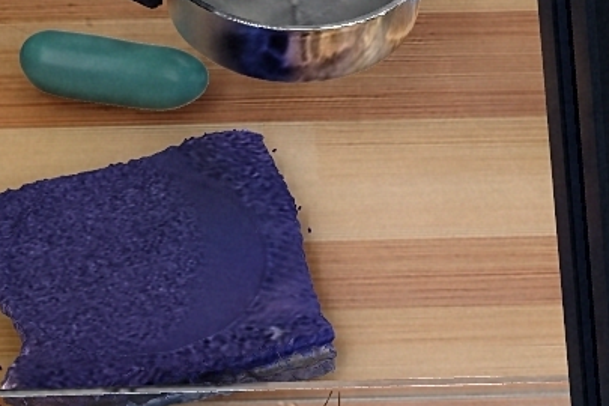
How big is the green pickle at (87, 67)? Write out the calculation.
Physical span ≈ 7.0 cm
Opposite edges: (19, 58), (207, 84)
Span in pixels = sqrt((207 - 19)^2 + (84 - 58)^2) = 190 px
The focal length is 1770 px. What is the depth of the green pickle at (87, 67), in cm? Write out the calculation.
Distance from the camera = focal length * physical span / span in pixels = 1770 * 7.0 / 190 = 65.2 cm
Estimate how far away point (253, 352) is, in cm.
54.5
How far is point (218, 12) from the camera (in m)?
0.574
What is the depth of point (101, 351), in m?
0.548
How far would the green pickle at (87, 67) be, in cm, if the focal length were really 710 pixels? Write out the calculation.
Distance from the camera = focal length * physical span / span in pixels = 710 * 7.0 / 190 = 26.2 cm
